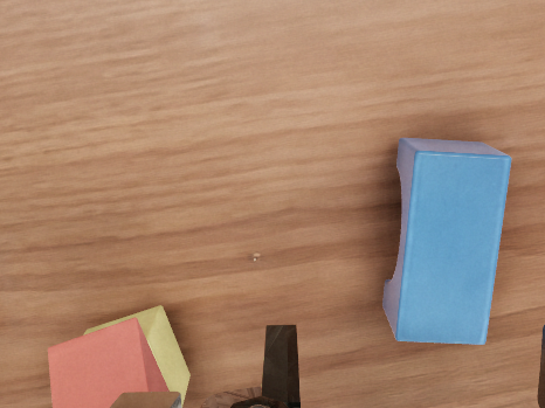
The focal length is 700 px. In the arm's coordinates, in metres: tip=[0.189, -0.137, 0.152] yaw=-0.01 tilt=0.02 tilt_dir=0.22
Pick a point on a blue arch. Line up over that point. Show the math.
Blue arch: at (422, 309)
Spot straight below the gripper: (372, 261)
Gap right in the picture ~ 0.011 m
Gap up in the picture ~ -0.005 m
Picture right, in the arm's axes = (cos(yaw), sin(yaw)) = (cos(-0.01), sin(-0.01)) = (1.000, -0.010)
Picture up, in the arm's axes = (-sin(yaw), cos(yaw)) = (0.010, 1.000)
Move = gap right * picture right + gap up * picture up = 0.011 * (1.000, -0.010) + (-0.005) * (0.010, 1.000) = (0.011, -0.005) m
Target = tip + move = (0.189, -0.137) + (0.011, -0.005) = (0.200, -0.142) m
Distance to move = sqrt(0.011**2 + (-0.005)**2) = 0.012 m
Already lined up (within 0.02 m)? 0.012 < 0.02, so yes
